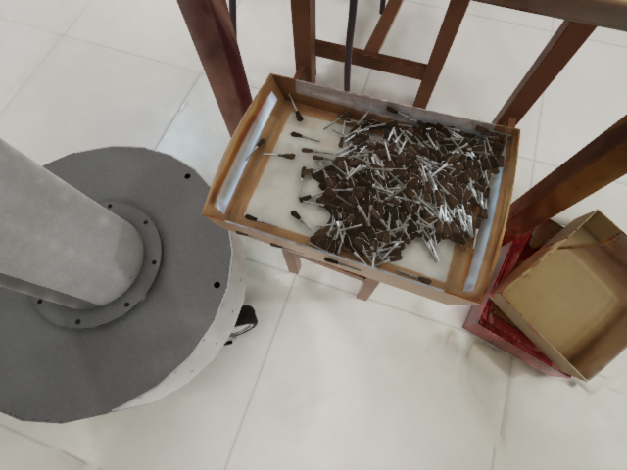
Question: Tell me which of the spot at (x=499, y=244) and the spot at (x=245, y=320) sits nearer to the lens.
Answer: spot at (x=499, y=244)

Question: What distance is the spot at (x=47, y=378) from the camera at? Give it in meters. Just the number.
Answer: 0.588

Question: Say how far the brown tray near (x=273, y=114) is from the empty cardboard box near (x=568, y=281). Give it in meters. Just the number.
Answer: 0.826

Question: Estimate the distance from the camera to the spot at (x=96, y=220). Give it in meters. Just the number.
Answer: 0.528

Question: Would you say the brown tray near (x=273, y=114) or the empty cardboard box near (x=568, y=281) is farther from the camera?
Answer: empty cardboard box

